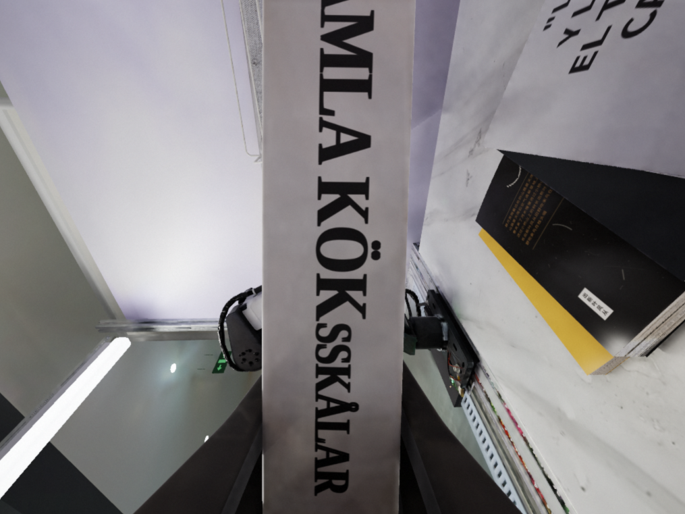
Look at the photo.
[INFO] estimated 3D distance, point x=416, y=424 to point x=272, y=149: 3 in
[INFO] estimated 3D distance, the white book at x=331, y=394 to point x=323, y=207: 2 in
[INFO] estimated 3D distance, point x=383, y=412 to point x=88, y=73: 32 in
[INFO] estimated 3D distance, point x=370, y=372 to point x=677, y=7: 9 in
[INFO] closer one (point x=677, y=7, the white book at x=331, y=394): the white book at x=331, y=394
